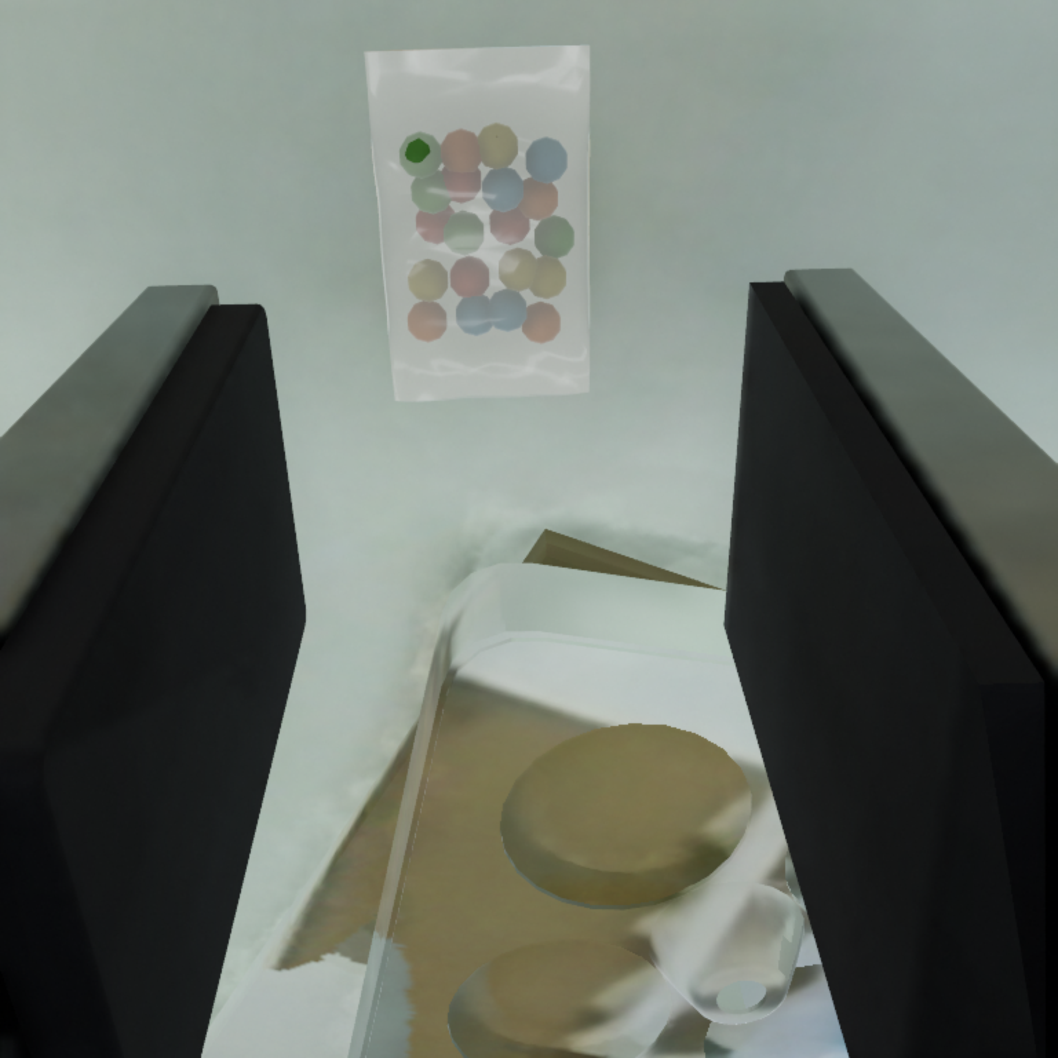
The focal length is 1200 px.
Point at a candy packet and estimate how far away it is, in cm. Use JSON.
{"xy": [511, 113], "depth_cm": 10.3}
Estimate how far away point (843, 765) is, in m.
0.052
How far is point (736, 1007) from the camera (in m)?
0.134
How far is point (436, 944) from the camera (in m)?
0.134
